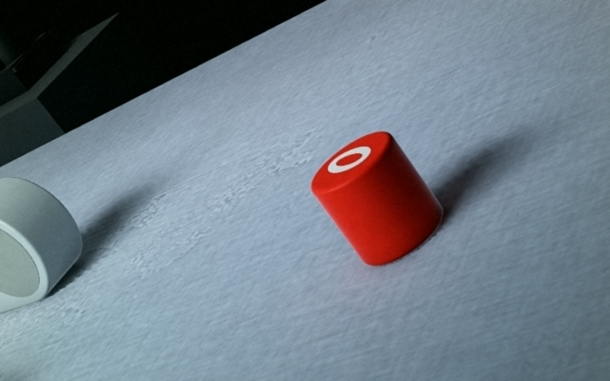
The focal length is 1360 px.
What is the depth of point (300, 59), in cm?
64.2
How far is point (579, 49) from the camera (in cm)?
44.0
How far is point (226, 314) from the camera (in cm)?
43.6
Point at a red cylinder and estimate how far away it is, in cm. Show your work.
Pixel: (398, 199)
Edges: (341, 148), (413, 250)
Size in pixels = √((413 - 341)² + (250 - 148)²) = 125 px
True size ≈ 3.8 cm
Distance from the camera = focal length × true size / size in pixels = 1360 × 3.8 / 125 = 41.3 cm
